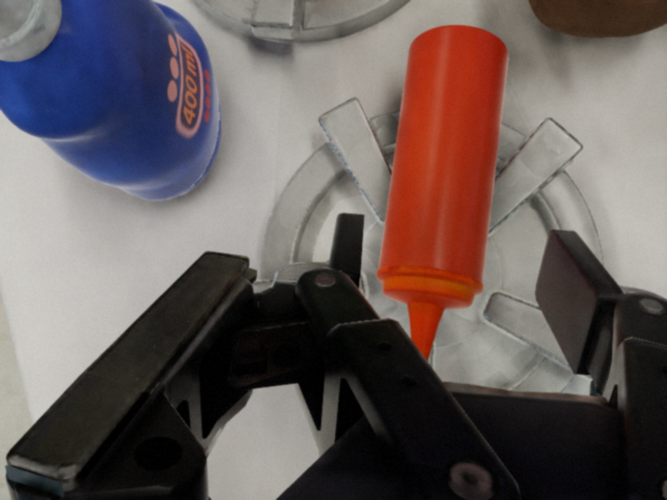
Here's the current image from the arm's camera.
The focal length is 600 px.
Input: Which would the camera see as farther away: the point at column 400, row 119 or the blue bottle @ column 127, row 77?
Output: The point at column 400, row 119, it's more distant.
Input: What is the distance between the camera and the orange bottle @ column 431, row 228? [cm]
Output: Approximately 18.4 centimeters.
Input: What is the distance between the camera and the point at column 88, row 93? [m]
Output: I'd say 0.163 meters.
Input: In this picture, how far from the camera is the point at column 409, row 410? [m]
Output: The depth is 0.081 meters.
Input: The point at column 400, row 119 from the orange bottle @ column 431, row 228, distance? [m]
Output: Roughly 0.045 meters in a straight line.
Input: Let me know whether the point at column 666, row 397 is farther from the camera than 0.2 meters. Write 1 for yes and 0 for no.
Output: 0
